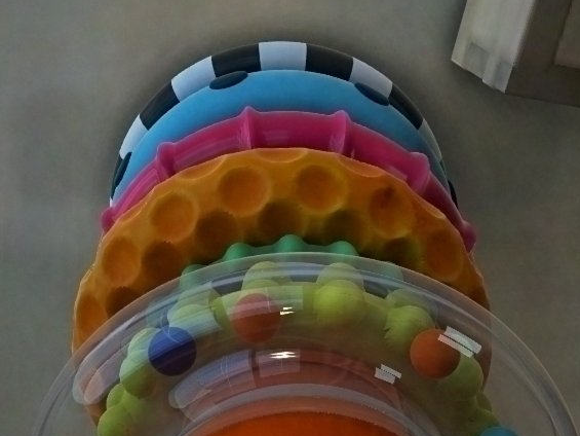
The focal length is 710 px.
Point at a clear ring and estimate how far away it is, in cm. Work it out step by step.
Pixel: (476, 377)
Opposite edges: (48, 391), (559, 391)
Size in pixels = 559 - 48 = 511 px
Real size ≈ 6.7 cm
Depth = focal length · real size / size in pixels = 710 · 6.7 / 511 = 9.3 cm
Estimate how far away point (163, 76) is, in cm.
22.1
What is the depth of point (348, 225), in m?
0.13
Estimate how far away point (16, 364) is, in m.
0.26
